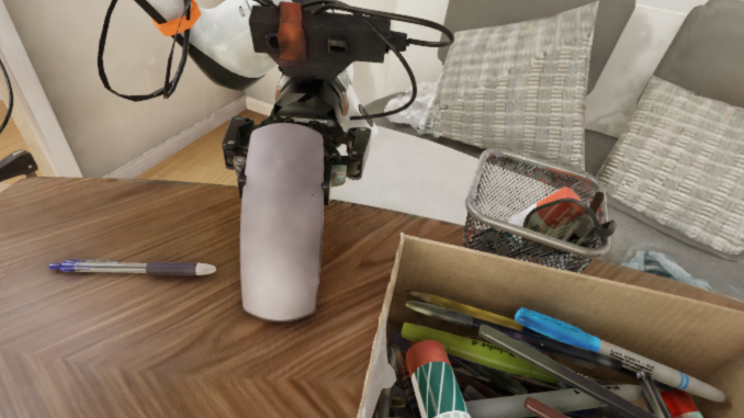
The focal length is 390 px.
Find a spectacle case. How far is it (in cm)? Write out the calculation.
Location: (294, 270)
Opposite edges: (282, 122), (282, 321)
Apparent size = 321 - 122 = 199 px
True size ~ 16.1 cm
Distance from the camera = focal length * true size / apparent size = 390 * 16.1 / 199 = 31.6 cm
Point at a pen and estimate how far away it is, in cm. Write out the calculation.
Location: (162, 269)
Opposite edges: (49, 265), (216, 269)
Apparent size = sqrt((216 - 49)**2 + (269 - 265)**2) = 167 px
True size ~ 14.2 cm
Distance from the camera = focal length * true size / apparent size = 390 * 14.2 / 167 = 33.2 cm
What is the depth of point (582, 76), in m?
1.156
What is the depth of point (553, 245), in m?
0.262
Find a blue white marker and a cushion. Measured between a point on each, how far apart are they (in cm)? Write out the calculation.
Blue white marker: pixel (657, 368), depth ~ 24.9 cm
Cushion: pixel (663, 177), depth ~ 120.2 cm
Gap across the image ~ 75.0 cm
Depth gap = 120.2 - 24.9 = 95.3 cm
Total distance = sqrt(gap across the image**2 + depth gap**2) = sqrt(75.0**2 + 95.3**2) = 121.3 cm
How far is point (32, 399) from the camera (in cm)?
26.3
